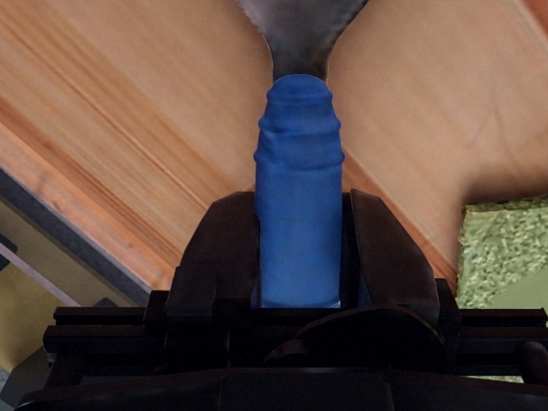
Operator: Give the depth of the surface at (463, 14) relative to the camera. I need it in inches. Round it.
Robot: Approximately 7 in.
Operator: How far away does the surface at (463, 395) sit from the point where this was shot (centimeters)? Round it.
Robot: 11 cm, roughly.
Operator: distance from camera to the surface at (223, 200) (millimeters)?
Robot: Approximately 162 mm.
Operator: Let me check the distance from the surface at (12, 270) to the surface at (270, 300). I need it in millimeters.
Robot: Roughly 772 mm in a straight line.
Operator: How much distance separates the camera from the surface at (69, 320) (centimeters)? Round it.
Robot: It's 13 cm away.
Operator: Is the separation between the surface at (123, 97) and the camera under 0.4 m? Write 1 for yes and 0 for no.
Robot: 1
